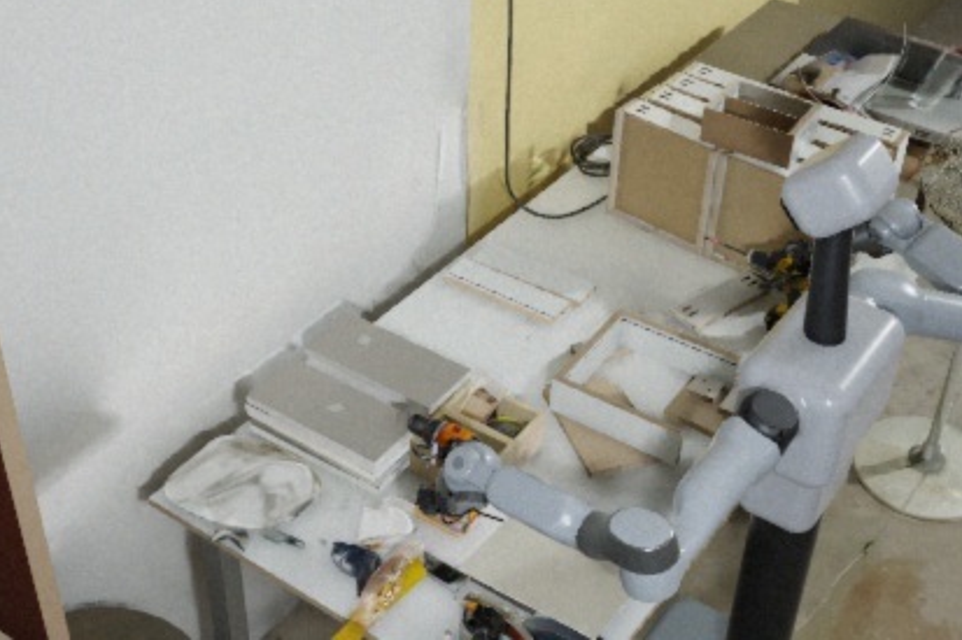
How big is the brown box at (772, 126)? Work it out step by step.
Physical size ≈ 25.8 cm
Opposite edges: (706, 104), (812, 140)
Size in the image = √((812 - 706)² + (140 - 104)²) = 112 px
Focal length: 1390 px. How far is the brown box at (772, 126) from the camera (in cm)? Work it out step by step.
Distance from the camera = focal length × physical size / size in the image = 1390 × 25.8 / 112 = 320.2 cm
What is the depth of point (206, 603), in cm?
323.2
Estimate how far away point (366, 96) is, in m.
2.99
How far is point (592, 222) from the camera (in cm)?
346.1
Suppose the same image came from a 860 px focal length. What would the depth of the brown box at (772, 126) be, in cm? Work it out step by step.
Distance from the camera = focal length × physical size / size in the image = 860 × 25.8 / 112 = 198.1 cm
